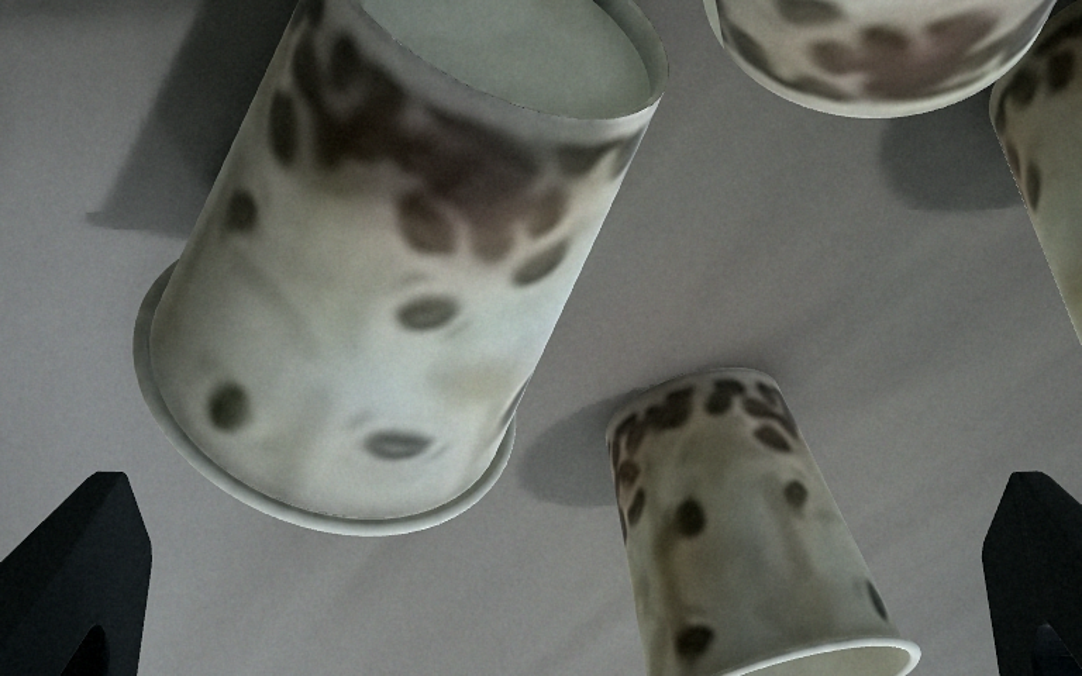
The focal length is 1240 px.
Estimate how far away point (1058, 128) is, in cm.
26.0
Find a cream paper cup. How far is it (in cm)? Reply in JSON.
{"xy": [762, 545], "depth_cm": 33.2}
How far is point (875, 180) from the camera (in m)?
0.30
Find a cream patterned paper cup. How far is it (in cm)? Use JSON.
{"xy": [433, 207], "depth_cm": 18.3}
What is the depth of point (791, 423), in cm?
36.8
